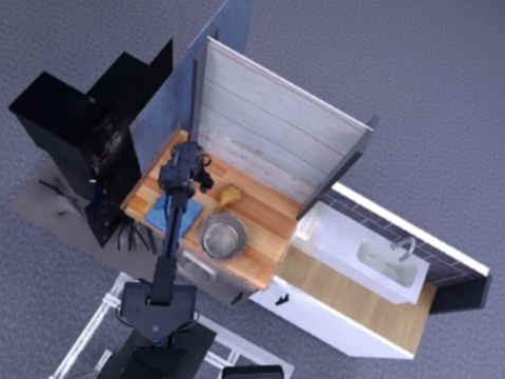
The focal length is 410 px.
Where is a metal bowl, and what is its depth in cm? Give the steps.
Position in the image: (228, 231)
Opposite edges: (198, 236), (246, 236)
Span in the image = 246 - 198 = 48 px
Real span ≈ 11.9 cm
Depth = focal length × real span / span in the image = 410 × 11.9 / 48 = 101.6 cm
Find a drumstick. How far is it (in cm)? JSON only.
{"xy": [234, 196], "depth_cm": 104.4}
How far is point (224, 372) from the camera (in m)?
0.578
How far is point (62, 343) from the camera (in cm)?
140.4
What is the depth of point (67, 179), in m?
1.451
